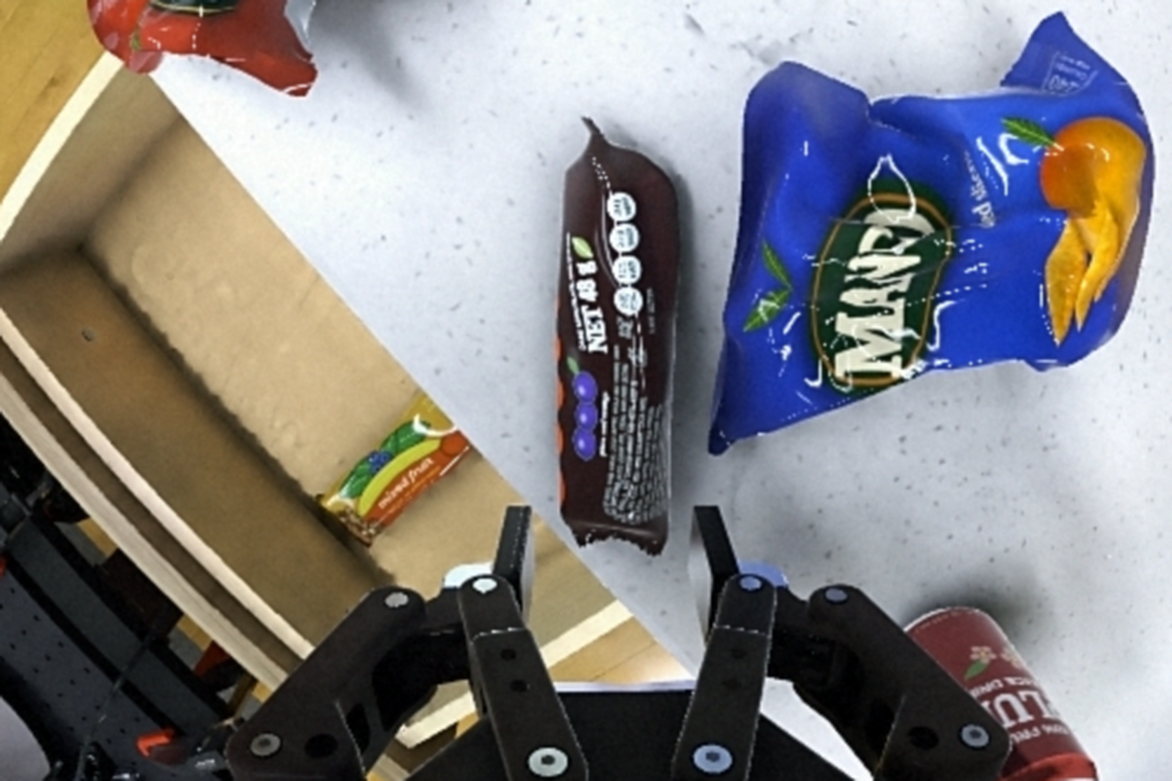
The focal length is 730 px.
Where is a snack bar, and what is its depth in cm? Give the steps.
Pixel: (375, 495)
Edges: (371, 449), (418, 498)
Size in the image = √((418 - 371)² + (498 - 449)²) = 68 px
Real size ≈ 3.8 cm
Distance from the camera = focal length × real size / size in the image = 730 × 3.8 / 68 = 40.8 cm
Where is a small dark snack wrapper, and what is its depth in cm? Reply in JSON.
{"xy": [629, 217], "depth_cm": 18.5}
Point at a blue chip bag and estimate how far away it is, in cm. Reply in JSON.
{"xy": [857, 196], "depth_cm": 16.9}
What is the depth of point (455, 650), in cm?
15.3
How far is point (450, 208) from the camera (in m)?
0.21
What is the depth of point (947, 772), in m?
0.10
